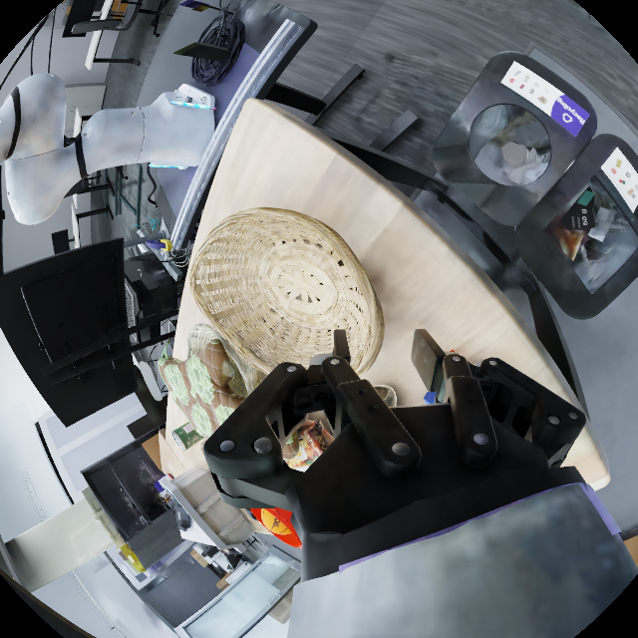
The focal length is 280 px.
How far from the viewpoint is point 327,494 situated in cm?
6.1

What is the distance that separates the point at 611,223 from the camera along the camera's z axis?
40.3cm

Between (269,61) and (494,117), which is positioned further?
(494,117)

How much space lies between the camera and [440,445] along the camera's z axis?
7.4 centimetres

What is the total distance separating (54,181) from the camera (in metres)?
0.257

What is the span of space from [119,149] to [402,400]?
1.811 ft

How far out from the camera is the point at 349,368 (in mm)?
114

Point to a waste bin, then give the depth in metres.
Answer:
(490, 125), 0.614 metres

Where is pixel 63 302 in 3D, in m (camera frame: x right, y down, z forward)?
(-1.308, -0.084, 1.018)

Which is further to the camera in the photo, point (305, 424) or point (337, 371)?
point (305, 424)

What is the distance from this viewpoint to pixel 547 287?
47.7cm

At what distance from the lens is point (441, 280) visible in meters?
0.210

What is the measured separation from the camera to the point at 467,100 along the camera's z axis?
0.431m

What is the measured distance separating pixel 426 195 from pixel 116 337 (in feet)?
6.002

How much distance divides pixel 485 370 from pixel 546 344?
462mm

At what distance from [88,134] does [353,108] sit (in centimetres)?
120.4

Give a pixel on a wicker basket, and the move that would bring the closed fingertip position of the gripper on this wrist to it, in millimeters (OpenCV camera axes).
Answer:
[334, 303], offset (-21, -29, 109)

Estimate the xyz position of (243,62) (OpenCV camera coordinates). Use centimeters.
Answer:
(-13.4, -45.7, 34.0)

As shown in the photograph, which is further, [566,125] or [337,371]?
[566,125]
